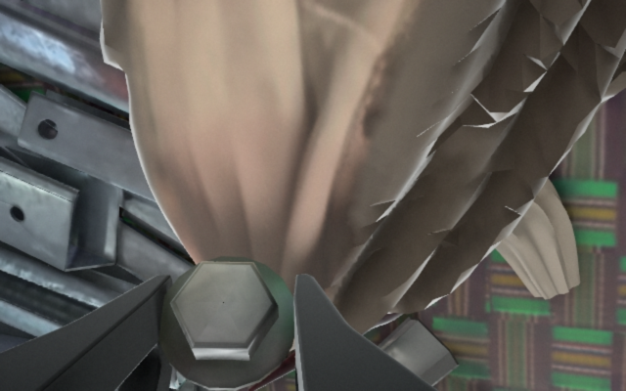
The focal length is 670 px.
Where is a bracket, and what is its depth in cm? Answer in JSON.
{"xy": [102, 154], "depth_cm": 34.4}
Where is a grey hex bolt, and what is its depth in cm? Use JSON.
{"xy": [225, 348], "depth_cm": 11.0}
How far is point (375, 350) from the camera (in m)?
0.084
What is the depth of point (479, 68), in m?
0.155
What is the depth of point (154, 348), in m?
0.118
